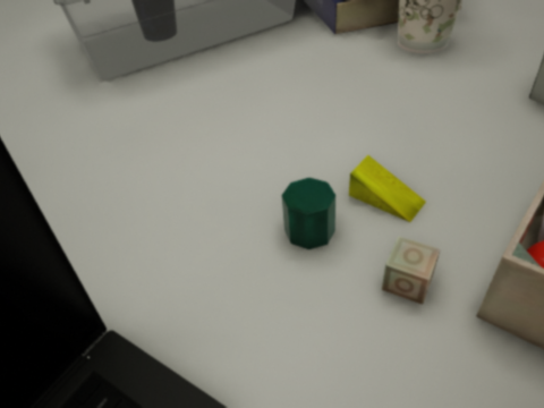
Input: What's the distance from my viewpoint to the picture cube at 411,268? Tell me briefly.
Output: Close to 0.309 m.
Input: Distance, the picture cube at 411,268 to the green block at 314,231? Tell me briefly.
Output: Around 0.076 m, point to point.
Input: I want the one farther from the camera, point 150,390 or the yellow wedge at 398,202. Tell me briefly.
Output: The yellow wedge at 398,202.
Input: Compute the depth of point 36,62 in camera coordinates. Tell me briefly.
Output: It's about 0.647 m away.
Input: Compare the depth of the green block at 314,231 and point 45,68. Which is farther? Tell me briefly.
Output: Point 45,68, by depth.
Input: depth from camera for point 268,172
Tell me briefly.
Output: I'd estimate 0.434 m.
